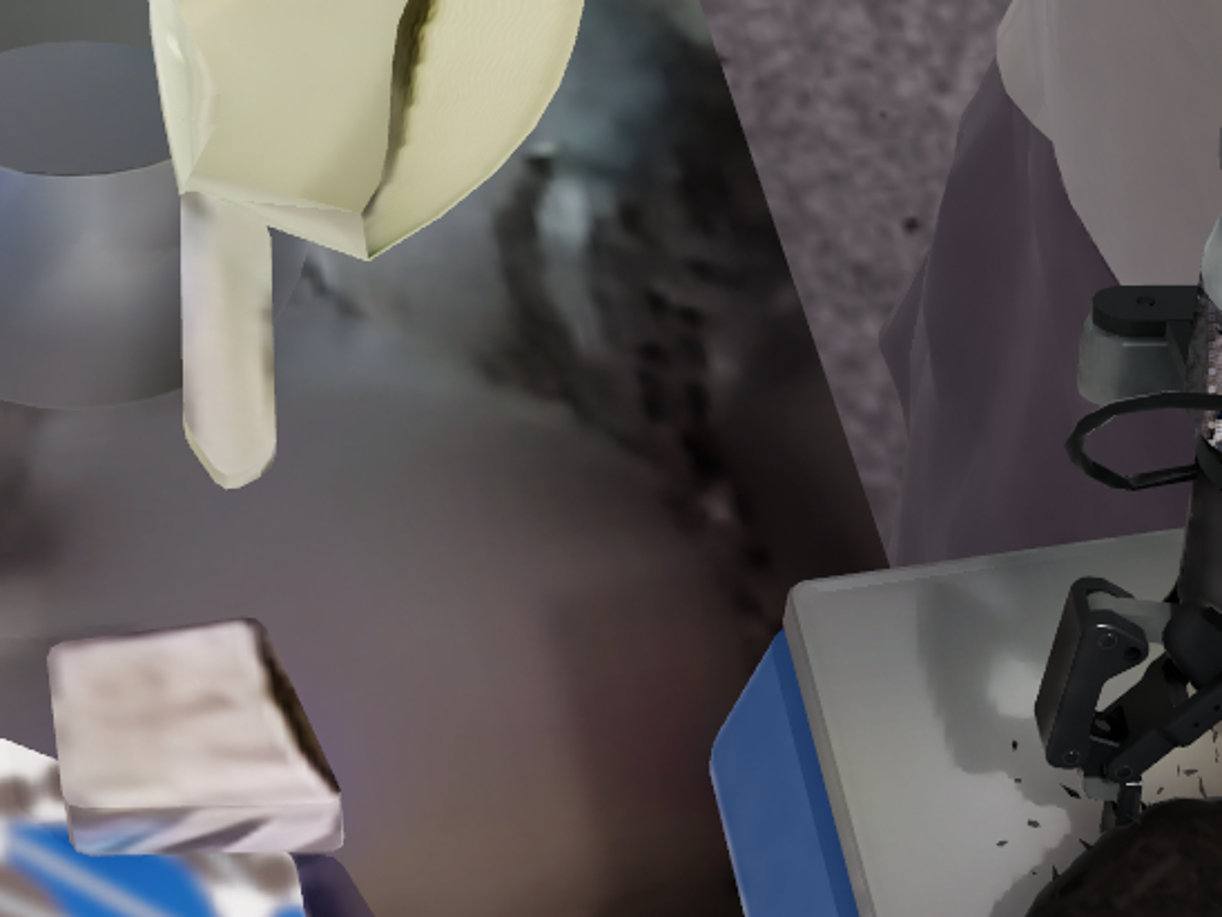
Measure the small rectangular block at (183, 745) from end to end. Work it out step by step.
Physical size ≈ 9.1 cm
Opposite edges: (58, 759), (314, 731)
Apparent size = √((314 - 58)² + (759 - 731)²) = 258 px
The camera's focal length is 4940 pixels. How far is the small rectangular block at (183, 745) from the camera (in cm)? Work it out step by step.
Distance = focal length · physical size / apparent size = 4940 · 9.1 / 258 = 174.2 cm
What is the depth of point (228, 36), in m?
1.832
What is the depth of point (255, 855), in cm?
176.9
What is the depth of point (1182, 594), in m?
1.563
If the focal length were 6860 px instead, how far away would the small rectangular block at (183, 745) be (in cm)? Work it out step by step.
Distance = focal length · physical size / apparent size = 6860 · 9.1 / 258 = 242.0 cm
